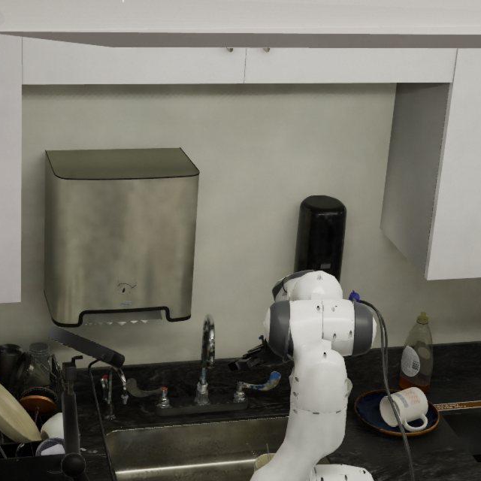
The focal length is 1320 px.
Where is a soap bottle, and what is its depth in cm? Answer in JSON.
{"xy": [412, 358], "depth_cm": 354.4}
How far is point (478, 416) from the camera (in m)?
3.553
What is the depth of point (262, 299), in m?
3.431
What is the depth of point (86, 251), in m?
3.019
